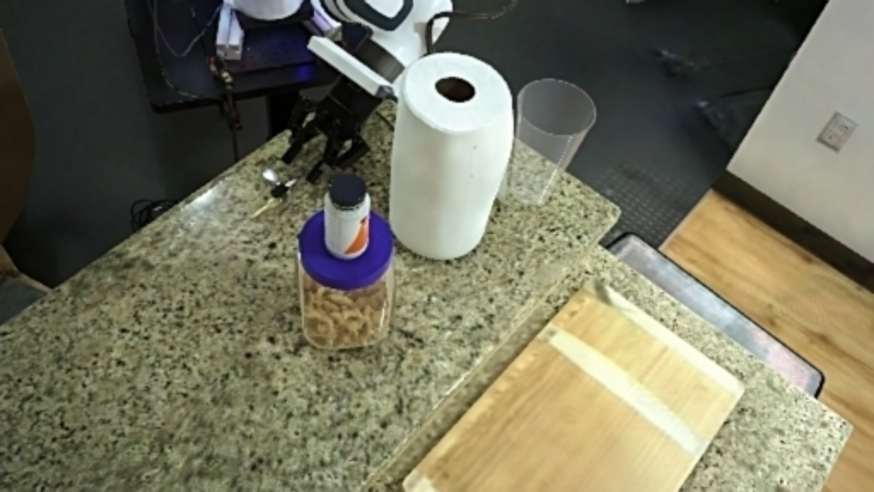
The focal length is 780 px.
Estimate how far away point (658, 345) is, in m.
1.213
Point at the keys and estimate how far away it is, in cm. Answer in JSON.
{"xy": [275, 204], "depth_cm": 116.9}
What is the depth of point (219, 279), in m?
1.088
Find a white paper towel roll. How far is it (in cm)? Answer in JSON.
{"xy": [439, 137], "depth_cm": 92.7}
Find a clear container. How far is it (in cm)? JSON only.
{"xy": [560, 122], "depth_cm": 117.3}
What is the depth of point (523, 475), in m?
1.063
